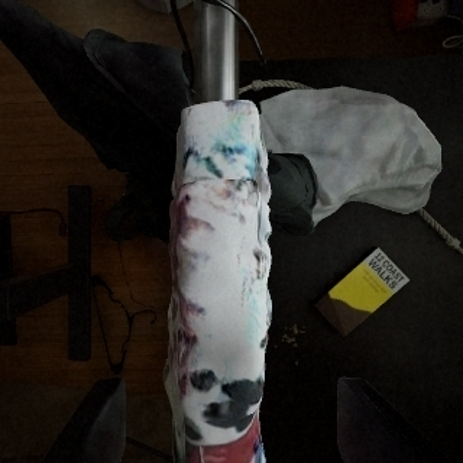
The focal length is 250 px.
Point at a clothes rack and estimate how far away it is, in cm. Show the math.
Pixel: (216, 73)
Opposite edges: (216, 5), (216, 100)
Size in pixels = 100 − 5 = 95 px
True size ≈ 4.0 cm
Depth = focal length × true size ÷ size in pixels = 250 × 4.0 ÷ 95 = 10.5 cm
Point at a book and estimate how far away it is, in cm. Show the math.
Pixel: (356, 301)
Opposite edges: (328, 319), (392, 262)
Size in pixels = √((392 − 328)² + (319 − 262)²) = 86 px
True size ≈ 17.2 cm
Depth = focal length × true size ÷ size in pixels = 250 × 17.2 ÷ 86 = 50.0 cm
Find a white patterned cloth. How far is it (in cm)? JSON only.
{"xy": [222, 395], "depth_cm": 10.7}
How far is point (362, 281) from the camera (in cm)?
49.8
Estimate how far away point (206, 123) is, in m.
0.10
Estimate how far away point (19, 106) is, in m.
0.98
